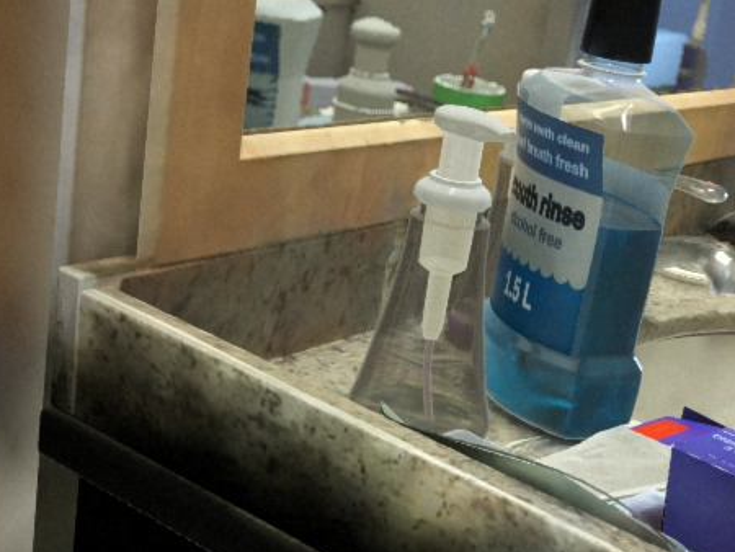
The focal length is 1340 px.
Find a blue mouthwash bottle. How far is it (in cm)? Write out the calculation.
Position in the image: (575, 245)
Edge pixels: (557, 436), (614, 60)
Span in pixels = sqrt((614 - 557)^2 + (436 - 60)^2) = 380 px
Physical span ≈ 22.4 cm
Distance = focal length * physical span / span in pixels = 1340 * 22.4 / 380 = 79.0 cm
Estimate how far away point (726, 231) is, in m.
1.312
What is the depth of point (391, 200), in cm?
89.8
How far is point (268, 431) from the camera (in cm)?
64.1
